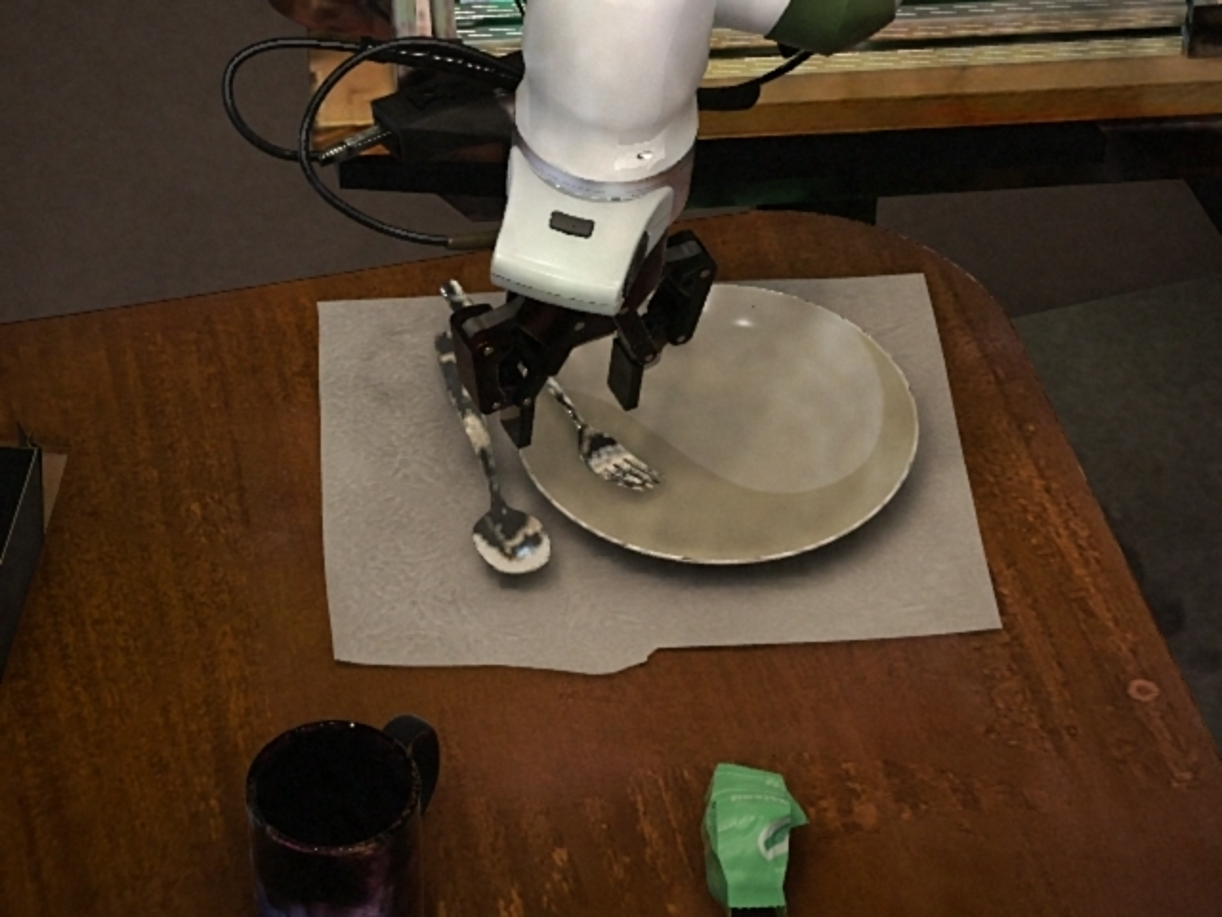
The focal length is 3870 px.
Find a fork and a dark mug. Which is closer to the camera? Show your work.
Fork: at (596, 449), depth: about 209.6 cm
Dark mug: at (316, 854), depth: about 178.7 cm
Depths: 178.7 < 209.6
Answer: dark mug
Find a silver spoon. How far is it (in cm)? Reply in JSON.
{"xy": [497, 532], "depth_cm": 206.5}
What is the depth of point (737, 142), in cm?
230.0
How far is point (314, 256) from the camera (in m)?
3.425
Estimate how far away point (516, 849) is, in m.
1.913
